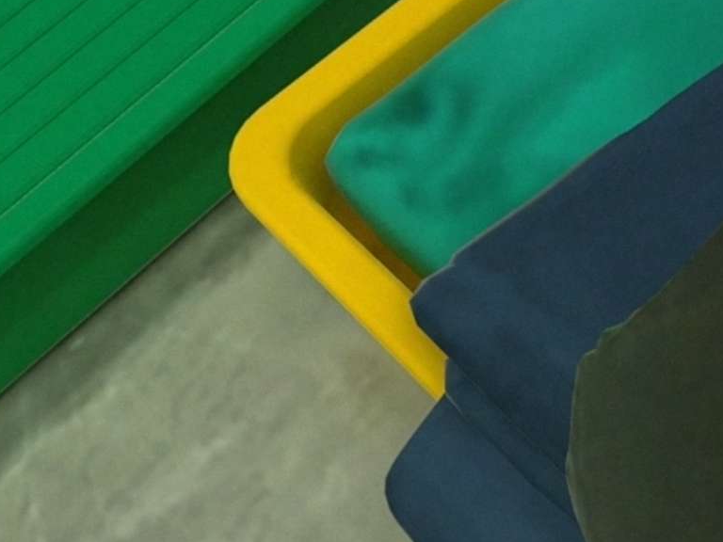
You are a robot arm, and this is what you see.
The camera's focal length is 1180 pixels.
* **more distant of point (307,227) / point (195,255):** Point (195,255).
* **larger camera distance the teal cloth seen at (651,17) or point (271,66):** Point (271,66).
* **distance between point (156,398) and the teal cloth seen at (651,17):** 16.1 cm.
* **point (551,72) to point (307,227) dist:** 6.5 cm.
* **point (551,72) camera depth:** 26.8 cm.
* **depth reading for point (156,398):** 32.1 cm.
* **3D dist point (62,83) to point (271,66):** 10.1 cm.
